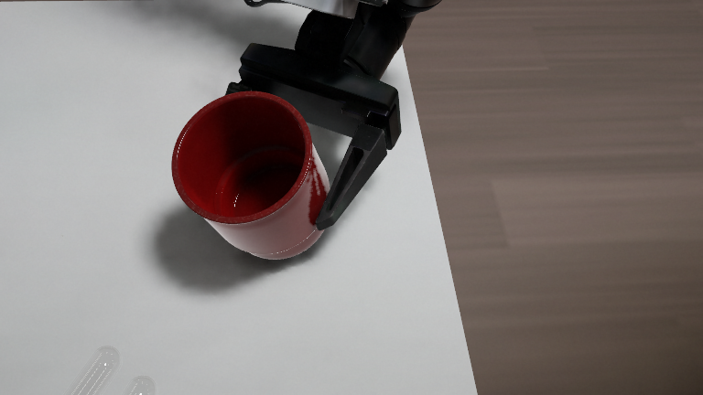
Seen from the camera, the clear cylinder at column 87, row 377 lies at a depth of 43.1 cm.
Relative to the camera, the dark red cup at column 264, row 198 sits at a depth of 52.5 cm.
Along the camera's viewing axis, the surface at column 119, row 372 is 45.4 cm out.
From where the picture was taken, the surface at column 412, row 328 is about 48.1 cm away.
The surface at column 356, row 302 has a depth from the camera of 49.3 cm.
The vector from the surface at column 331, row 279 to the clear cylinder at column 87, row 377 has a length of 15.7 cm.
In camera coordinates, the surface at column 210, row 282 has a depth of 50.0 cm.
